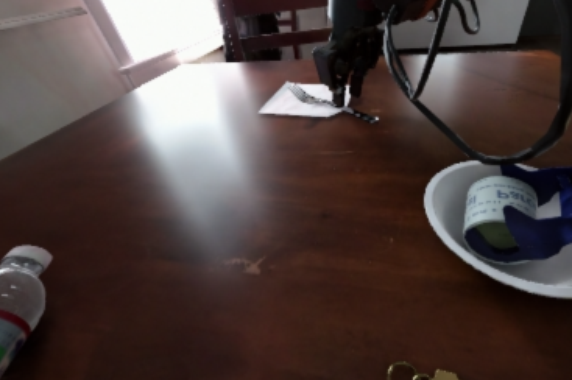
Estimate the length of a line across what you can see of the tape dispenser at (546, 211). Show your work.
Physical size ≈ 6.8 cm
Endpoints: (546, 168), (547, 258)
Size in pixels = √((547 - 546)² + (258 - 168)²) = 90 px
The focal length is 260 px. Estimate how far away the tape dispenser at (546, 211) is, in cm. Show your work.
Distance = focal length × physical size / size in pixels = 260 × 6.8 / 90 = 19.6 cm
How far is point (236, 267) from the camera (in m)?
0.235
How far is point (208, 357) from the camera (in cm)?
18.1
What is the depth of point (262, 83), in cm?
61.6
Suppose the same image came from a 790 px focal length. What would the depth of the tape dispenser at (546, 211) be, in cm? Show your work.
Distance = focal length × physical size / size in pixels = 790 × 6.8 / 90 = 59.7 cm
